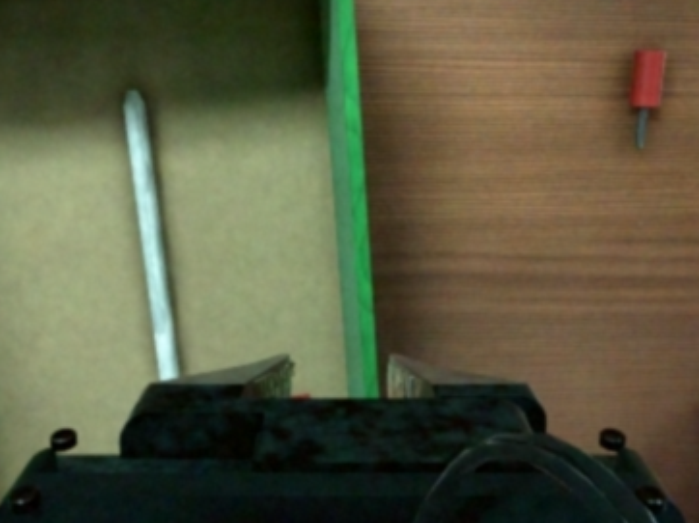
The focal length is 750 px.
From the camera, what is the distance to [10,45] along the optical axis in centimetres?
29.4

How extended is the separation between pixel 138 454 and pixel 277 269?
205mm

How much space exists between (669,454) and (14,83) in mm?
358

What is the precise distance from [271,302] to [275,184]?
54 mm

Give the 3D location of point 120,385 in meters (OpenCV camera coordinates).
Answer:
(-0.104, 0.055, 0.343)

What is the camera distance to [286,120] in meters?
0.315

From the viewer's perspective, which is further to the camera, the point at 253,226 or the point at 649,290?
the point at 649,290

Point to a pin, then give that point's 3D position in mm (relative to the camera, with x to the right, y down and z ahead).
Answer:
(643, 83), at (129, -78, 321)

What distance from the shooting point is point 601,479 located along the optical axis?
0.067 m

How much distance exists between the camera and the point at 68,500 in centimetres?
11.1

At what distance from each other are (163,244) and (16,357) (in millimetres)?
83

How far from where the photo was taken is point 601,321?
366 millimetres

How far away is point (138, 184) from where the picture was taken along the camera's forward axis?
309 millimetres

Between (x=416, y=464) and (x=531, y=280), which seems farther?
(x=531, y=280)

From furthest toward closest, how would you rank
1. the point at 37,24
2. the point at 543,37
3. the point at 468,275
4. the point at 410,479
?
the point at 468,275, the point at 543,37, the point at 37,24, the point at 410,479

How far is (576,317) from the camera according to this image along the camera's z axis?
14.33 inches

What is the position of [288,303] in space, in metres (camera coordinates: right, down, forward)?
(-0.028, 0.019, 0.340)

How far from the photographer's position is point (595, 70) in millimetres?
329
